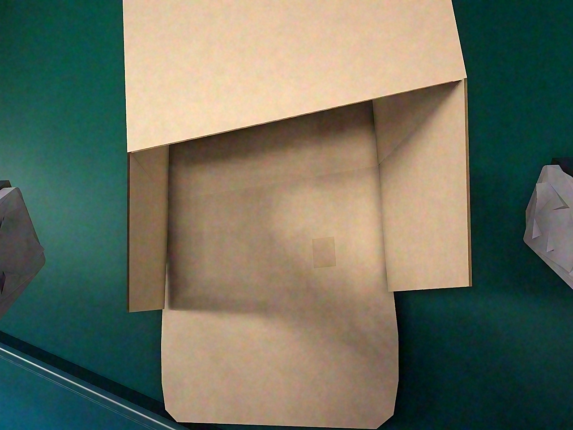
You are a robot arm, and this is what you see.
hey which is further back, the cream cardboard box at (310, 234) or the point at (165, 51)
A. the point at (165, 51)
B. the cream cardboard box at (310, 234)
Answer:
B
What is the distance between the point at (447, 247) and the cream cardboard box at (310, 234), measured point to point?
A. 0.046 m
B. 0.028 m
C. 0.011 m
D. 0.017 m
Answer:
A
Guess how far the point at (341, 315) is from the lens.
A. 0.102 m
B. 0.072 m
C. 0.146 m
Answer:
A
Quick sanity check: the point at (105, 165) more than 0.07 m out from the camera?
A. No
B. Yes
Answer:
B
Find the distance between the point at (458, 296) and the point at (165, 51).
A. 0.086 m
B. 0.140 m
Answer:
A
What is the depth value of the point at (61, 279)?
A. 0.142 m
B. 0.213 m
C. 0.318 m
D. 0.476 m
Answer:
A
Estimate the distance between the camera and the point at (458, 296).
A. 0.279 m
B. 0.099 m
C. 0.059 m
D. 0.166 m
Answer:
B
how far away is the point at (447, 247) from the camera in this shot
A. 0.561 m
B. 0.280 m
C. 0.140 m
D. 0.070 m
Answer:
D
